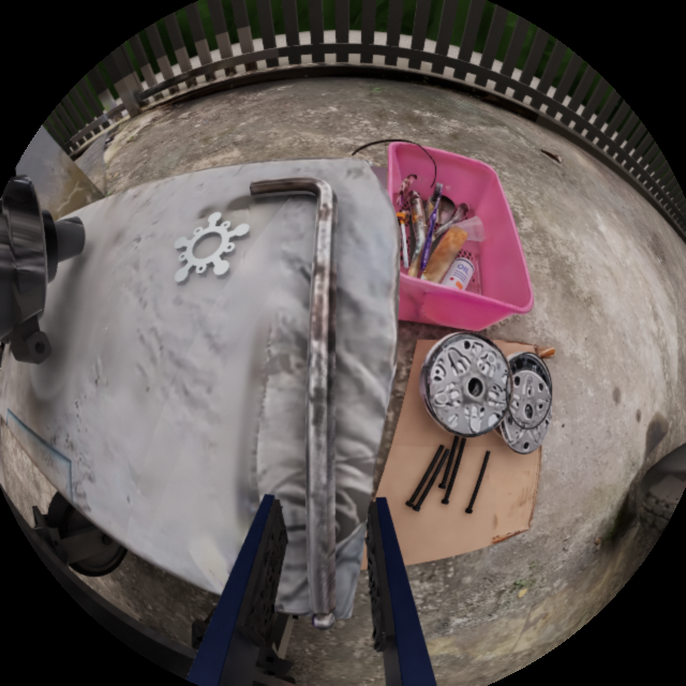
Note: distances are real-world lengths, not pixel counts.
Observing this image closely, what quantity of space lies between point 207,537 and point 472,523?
0.374m

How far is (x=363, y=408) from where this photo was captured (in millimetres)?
112

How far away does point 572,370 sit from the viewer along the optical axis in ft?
1.175

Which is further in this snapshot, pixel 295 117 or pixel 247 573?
pixel 295 117

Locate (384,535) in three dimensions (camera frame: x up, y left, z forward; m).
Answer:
(-0.058, -0.012, 0.061)

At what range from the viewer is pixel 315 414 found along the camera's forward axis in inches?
3.89

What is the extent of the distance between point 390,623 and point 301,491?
74 mm

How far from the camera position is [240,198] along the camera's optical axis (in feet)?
0.497

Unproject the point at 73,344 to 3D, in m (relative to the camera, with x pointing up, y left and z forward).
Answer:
(-0.001, 0.211, 0.120)

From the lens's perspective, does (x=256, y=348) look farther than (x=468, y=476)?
No

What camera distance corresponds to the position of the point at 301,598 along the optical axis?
81 millimetres

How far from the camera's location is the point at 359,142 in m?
0.540

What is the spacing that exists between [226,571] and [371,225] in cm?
21.1

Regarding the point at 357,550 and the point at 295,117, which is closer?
the point at 357,550

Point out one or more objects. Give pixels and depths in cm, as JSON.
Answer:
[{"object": "brown cardboard sheet", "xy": [411, 456], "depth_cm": 32.3}, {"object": "grey disc", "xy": [527, 391], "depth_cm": 29.7}, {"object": "large silver hex key", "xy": [314, 426], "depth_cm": 9.7}]

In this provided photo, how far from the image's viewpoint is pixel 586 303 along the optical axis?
1.320ft

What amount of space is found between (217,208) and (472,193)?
1.637ft

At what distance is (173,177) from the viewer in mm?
168
